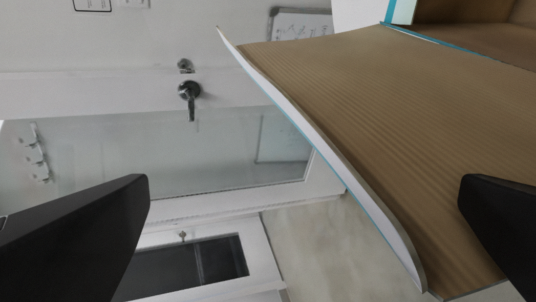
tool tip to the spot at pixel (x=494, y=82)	14.4 cm
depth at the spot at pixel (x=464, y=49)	21.5 cm
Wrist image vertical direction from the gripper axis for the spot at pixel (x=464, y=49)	Up
